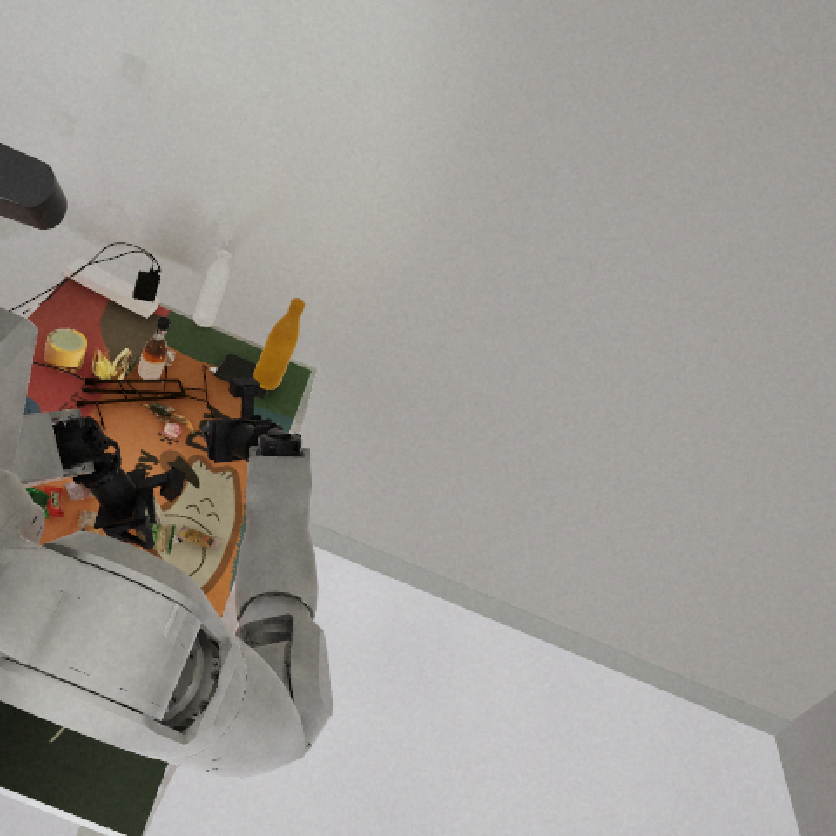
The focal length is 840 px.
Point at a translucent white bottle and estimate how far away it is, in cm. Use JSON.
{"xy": [206, 317], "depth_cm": 188.0}
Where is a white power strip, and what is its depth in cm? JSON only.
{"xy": [101, 284], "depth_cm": 184.0}
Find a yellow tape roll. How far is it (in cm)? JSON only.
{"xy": [70, 357], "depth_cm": 161.9}
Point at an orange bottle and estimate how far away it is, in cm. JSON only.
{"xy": [286, 337], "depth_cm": 171.3}
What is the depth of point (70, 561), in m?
0.516
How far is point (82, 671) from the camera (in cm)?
49.2
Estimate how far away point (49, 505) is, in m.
1.380
